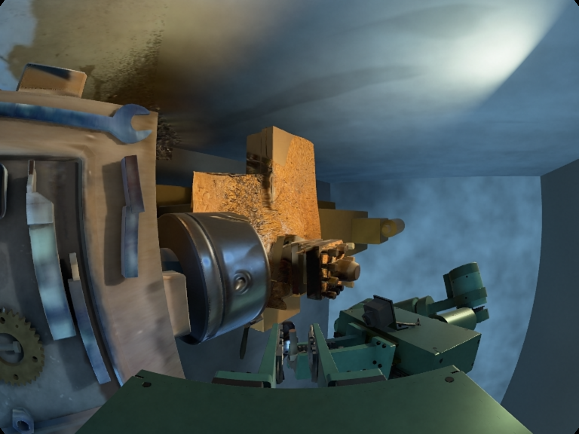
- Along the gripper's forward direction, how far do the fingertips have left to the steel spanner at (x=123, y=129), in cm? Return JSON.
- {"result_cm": 2.1}
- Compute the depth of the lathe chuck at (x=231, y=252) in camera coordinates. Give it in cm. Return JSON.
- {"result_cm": 36.7}
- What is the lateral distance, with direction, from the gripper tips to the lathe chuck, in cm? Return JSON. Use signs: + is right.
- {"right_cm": -9.2}
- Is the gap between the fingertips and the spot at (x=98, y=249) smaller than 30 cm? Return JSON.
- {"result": true}
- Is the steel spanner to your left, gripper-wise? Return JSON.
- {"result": true}
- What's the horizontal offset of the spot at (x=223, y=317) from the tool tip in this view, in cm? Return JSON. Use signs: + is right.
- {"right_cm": -10.5}
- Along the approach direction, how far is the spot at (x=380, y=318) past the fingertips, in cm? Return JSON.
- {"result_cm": 3.1}
